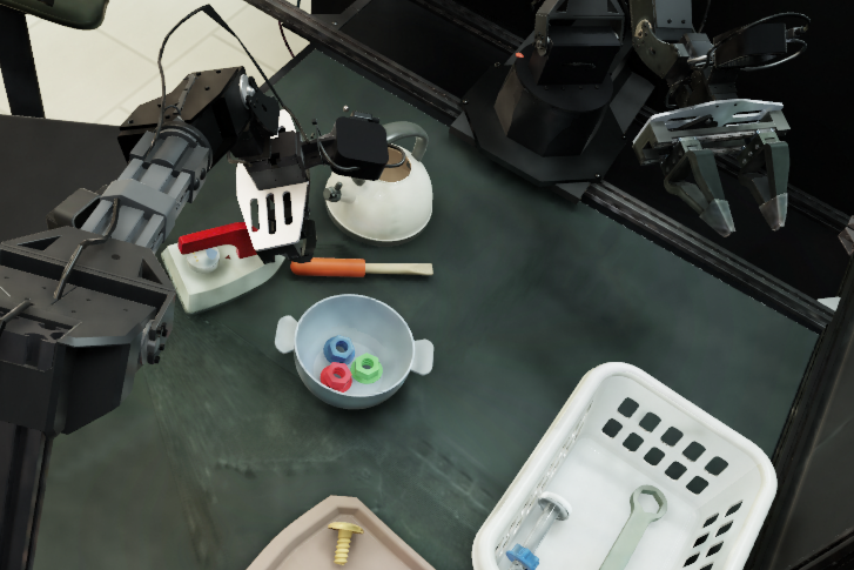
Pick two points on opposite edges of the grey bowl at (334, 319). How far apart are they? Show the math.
Real size ≈ 12.3 cm
Opposite edges: (319, 301), (392, 394)
Size in pixels = √((392 - 319)² + (394 - 301)²) = 118 px
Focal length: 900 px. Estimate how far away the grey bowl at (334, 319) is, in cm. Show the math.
Distance = focal length · real size / size in pixels = 900 · 12.3 / 118 = 93.8 cm
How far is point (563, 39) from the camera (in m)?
1.027
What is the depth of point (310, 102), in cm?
112.3
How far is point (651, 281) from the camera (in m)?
1.084
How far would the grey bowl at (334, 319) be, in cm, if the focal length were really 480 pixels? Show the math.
Distance = focal length · real size / size in pixels = 480 · 12.3 / 118 = 50.0 cm
